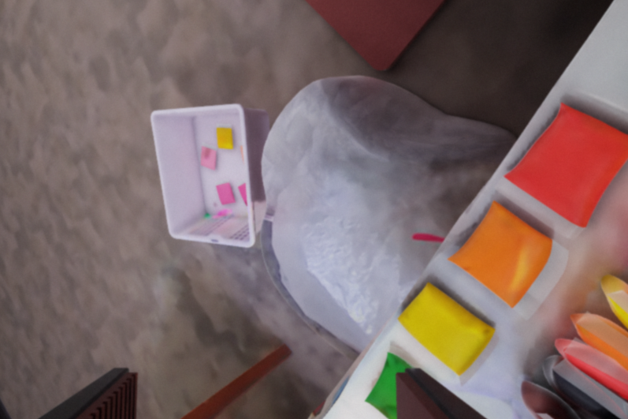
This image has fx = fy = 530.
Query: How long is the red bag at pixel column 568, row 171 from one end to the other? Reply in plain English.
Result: Maybe 3 inches.
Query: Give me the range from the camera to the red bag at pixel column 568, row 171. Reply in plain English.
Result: Estimated at 13 inches.
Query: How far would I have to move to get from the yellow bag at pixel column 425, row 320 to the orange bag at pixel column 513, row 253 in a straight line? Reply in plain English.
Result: That's roughly 4 inches.
